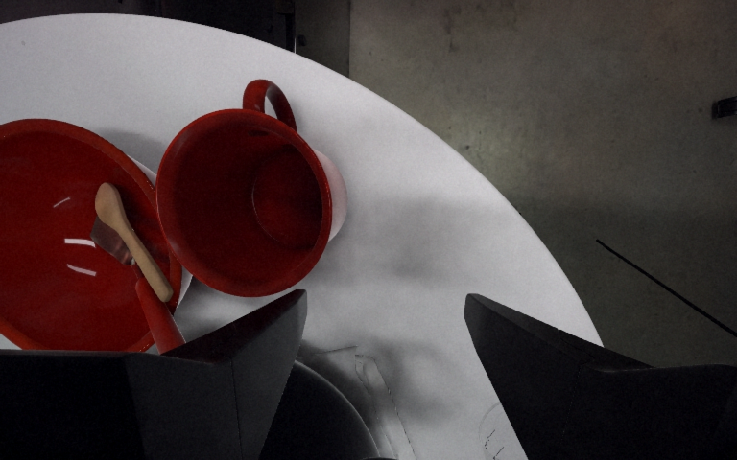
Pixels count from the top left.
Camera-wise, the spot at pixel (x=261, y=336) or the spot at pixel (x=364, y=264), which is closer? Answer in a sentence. Measured from the camera, the closer of the spot at pixel (x=261, y=336) and the spot at pixel (x=364, y=264) is the spot at pixel (x=261, y=336).
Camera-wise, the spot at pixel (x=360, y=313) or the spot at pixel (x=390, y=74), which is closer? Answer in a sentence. Measured from the camera, the closer of the spot at pixel (x=360, y=313) and the spot at pixel (x=390, y=74) is the spot at pixel (x=360, y=313).
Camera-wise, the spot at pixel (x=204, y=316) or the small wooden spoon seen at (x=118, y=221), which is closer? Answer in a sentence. Measured from the camera, the closer of the spot at pixel (x=204, y=316) and the small wooden spoon seen at (x=118, y=221) is the small wooden spoon seen at (x=118, y=221).
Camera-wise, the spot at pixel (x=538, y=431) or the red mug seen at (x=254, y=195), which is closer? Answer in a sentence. Measured from the camera, the closer of the spot at pixel (x=538, y=431) and the red mug seen at (x=254, y=195) is the spot at pixel (x=538, y=431).
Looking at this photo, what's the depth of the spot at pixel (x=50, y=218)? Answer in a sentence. The depth of the spot at pixel (x=50, y=218) is 21.0 cm.
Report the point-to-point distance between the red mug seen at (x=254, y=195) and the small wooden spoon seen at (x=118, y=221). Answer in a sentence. The direct distance between the red mug seen at (x=254, y=195) and the small wooden spoon seen at (x=118, y=221) works out to 9.2 cm.
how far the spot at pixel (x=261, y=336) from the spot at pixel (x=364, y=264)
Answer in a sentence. From the spot at pixel (x=261, y=336) to the spot at pixel (x=364, y=264) it is 14.9 cm.
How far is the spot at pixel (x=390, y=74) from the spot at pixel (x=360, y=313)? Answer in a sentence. The distance separating the spot at pixel (x=390, y=74) and the spot at pixel (x=360, y=313) is roughly 82.0 cm.
